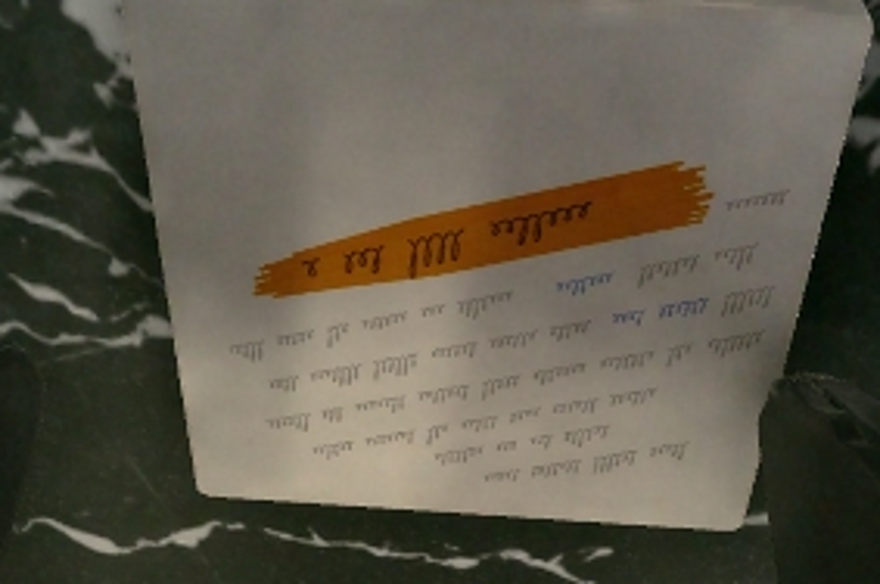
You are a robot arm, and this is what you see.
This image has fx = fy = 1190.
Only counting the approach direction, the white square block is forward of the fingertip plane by 0.010 m.
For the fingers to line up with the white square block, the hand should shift 0.019 m right.
